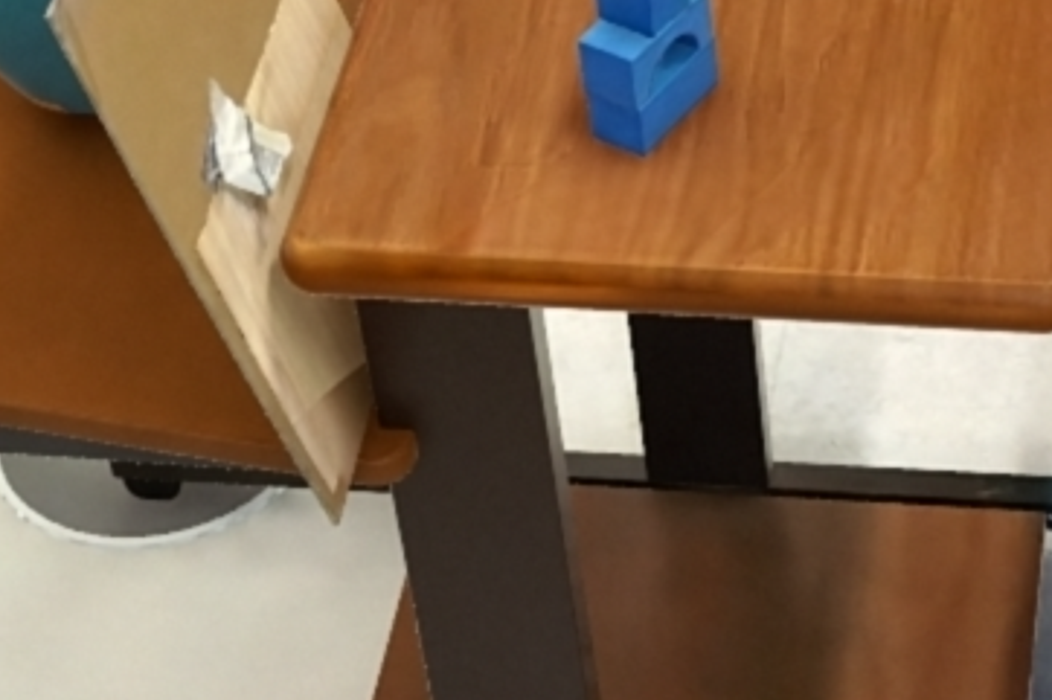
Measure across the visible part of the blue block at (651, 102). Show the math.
Actual span ≈ 6.6 cm
Endpoints: (595, 137), (717, 62)
Span in the image = √((717 - 595)² + (137 - 62)²) = 143 px
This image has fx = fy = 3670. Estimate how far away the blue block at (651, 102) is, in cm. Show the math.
Distance from the camera = focal length · actual span / span in the image = 3670 · 6.6 / 143 = 169.4 cm
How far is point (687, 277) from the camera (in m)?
1.57
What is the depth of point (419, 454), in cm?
172.1
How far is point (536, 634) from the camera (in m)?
1.79
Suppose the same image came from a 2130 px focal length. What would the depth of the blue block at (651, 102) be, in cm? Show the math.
Distance from the camera = focal length · actual span / span in the image = 2130 · 6.6 / 143 = 98.3 cm
